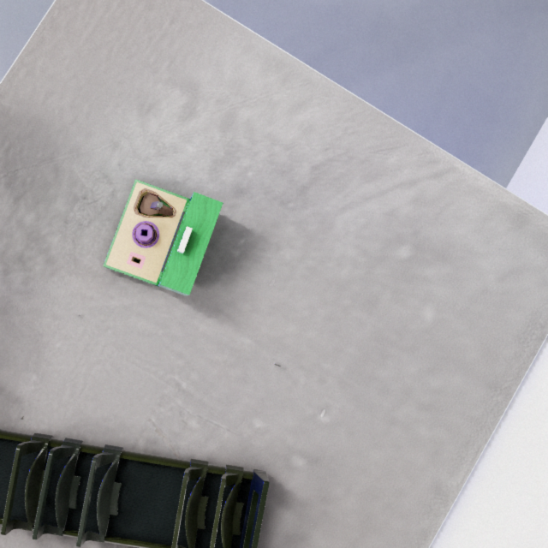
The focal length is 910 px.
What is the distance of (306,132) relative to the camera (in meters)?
1.18

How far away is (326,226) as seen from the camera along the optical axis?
117.7 centimetres

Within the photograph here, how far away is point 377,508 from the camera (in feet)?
3.79

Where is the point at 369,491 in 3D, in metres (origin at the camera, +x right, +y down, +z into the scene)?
(0.121, 0.276, 1.157)

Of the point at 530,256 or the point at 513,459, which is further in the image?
the point at 530,256

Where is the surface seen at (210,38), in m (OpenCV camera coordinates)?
(-0.083, -0.304, 1.183)

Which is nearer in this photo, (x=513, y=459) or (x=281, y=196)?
(x=513, y=459)

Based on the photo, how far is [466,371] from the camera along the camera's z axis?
1176mm

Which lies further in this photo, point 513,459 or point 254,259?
point 254,259

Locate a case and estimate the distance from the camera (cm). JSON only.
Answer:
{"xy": [173, 255], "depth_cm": 106.5}

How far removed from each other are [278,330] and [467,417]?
268 millimetres

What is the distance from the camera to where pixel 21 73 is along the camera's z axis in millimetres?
1163

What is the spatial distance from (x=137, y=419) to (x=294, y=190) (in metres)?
0.35

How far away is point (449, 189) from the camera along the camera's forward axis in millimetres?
1191

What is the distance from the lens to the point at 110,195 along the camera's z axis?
1.16 meters

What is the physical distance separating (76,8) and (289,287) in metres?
0.45

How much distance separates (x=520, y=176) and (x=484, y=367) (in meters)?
0.83

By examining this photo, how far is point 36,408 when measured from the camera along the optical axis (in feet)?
3.73
